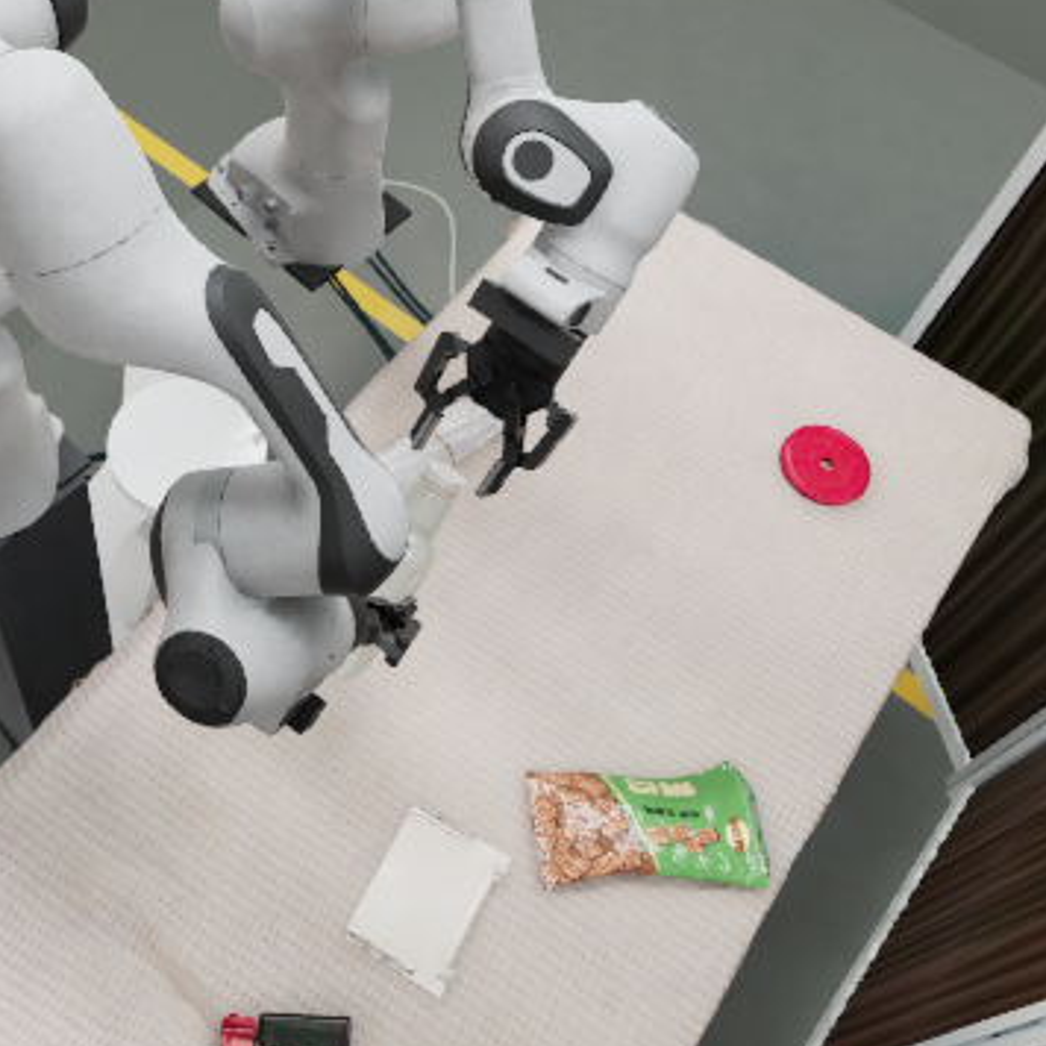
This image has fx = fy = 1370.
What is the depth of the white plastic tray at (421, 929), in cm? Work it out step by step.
Actual size ~ 13.4 cm
Edge pixels: (390, 967), (465, 831)
Apparent size = sqrt((465 - 390)**2 + (967 - 831)**2) = 155 px
Distance from the camera = focal length * actual size / apparent size = 1370 * 13.4 / 155 = 118.4 cm
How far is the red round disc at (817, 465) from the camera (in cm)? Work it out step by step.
Actual size ~ 10.1 cm
Edge pixels: (779, 465), (868, 465)
Apparent size = 868 - 779 = 89 px
Distance from the camera = focal length * actual size / apparent size = 1370 * 10.1 / 89 = 155.5 cm
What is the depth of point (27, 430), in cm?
131.2
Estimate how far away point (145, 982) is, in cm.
117.1
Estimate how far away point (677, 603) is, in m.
1.404
